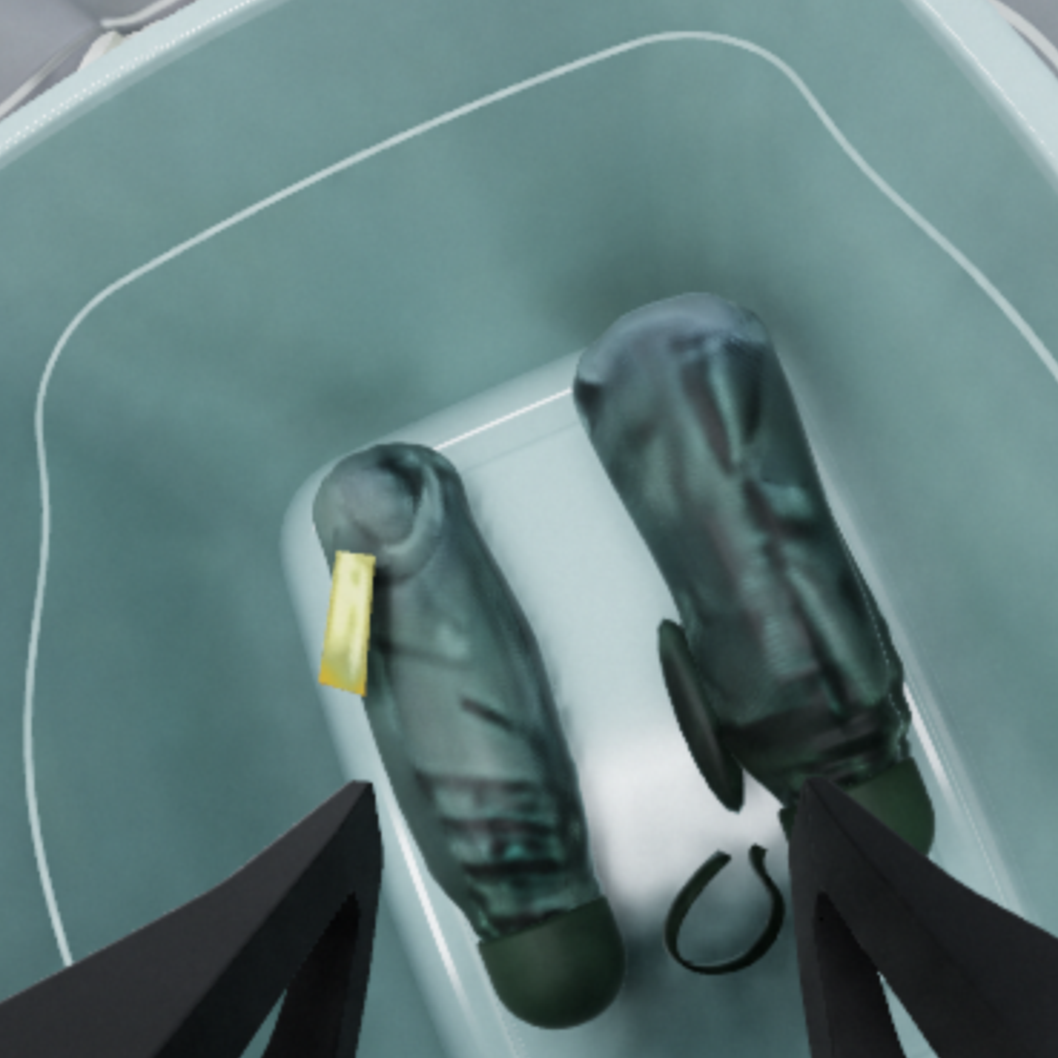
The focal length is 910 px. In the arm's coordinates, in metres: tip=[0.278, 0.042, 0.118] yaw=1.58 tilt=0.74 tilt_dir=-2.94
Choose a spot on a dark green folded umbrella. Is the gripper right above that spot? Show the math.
Dark green folded umbrella: at (689, 485)
Where the gripper would land: (671, 800)
Error right in the picture ≈ 0.008 m
Error up in the picture ≈ 0.082 m
Picture right, in the arm's axes = (cos(yaw), sin(yaw)) = (cos(1.58), sin(1.58)) = (-0.009, 1.000)
Picture up, in the arm's axes = (-sin(yaw), cos(yaw)) = (-1.000, -0.009)
Move = error right * picture right + error up * picture up = 0.008 * (-0.009, 1.000) + 0.082 * (-1.000, -0.009) = (-0.082, 0.007) m
New position = tip + move = (0.278, 0.042) + (-0.082, 0.007) = (0.196, 0.049) m
Length of the move = sqrt((-0.082)^2 + 0.007^2) = 0.082 m
Lined up (within 0.02 m)? 0.082 >= 0.02, so no
